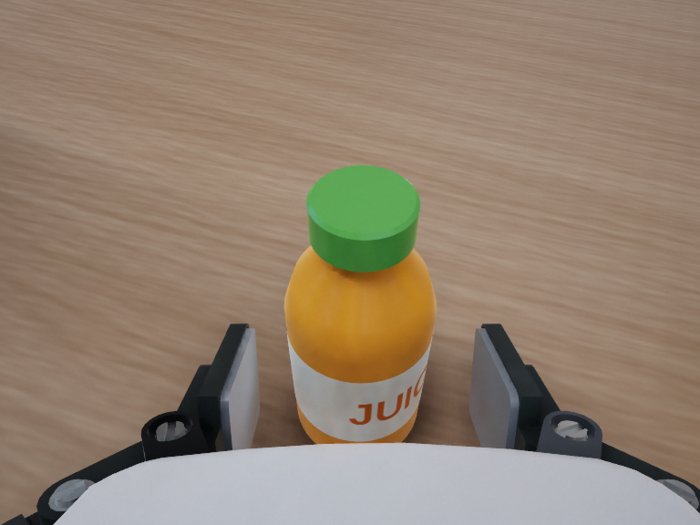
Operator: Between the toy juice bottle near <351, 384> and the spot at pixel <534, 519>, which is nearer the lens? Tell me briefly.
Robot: The spot at pixel <534, 519>.
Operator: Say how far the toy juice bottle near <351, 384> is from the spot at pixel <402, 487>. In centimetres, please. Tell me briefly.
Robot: Straight line: 6 cm.
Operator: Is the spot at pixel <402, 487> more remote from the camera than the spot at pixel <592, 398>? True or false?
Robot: false
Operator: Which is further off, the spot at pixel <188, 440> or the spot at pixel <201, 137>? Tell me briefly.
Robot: The spot at pixel <201, 137>.
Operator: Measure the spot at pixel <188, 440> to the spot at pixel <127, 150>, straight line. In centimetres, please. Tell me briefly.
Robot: approx 23 cm
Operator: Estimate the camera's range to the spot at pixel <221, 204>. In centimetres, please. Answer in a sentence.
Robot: It's about 27 cm away.
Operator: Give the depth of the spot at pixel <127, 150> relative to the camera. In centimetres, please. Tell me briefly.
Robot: Depth: 30 cm.
